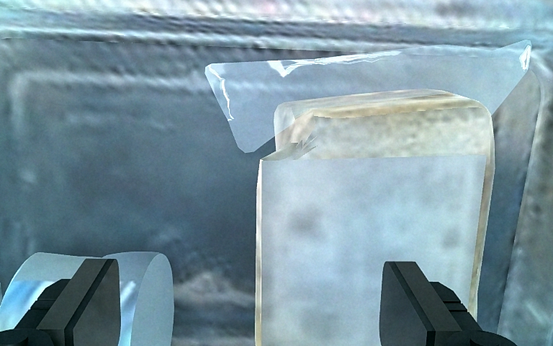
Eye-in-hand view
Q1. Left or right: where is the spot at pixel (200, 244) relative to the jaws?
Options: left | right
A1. left

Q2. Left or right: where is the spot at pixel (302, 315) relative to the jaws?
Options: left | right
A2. right

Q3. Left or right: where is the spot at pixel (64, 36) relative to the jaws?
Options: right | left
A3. left

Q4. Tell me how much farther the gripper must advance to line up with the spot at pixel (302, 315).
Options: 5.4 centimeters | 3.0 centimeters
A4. 5.4 centimeters

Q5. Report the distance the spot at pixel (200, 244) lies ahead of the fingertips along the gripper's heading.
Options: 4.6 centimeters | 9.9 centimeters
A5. 9.9 centimeters

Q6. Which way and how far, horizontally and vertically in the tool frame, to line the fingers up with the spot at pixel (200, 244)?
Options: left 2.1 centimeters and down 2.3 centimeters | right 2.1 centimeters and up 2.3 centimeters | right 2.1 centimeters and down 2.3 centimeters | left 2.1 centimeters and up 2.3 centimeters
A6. left 2.1 centimeters and down 2.3 centimeters

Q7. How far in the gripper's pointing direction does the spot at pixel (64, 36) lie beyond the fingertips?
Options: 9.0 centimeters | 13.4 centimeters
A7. 9.0 centimeters

